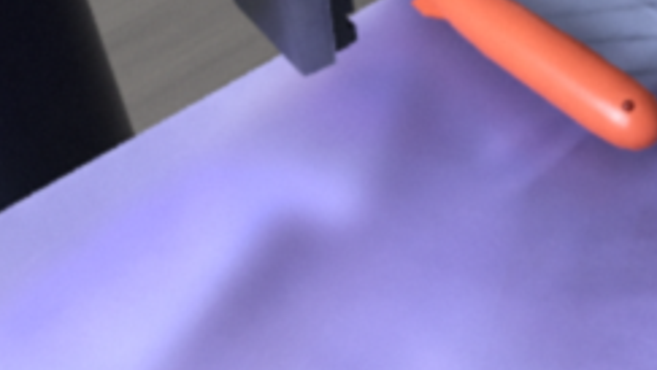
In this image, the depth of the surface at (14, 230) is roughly 0.20 m.
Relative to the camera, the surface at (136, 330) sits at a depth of 0.18 m.
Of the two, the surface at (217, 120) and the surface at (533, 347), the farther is the surface at (217, 120).
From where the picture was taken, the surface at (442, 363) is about 0.16 m away.
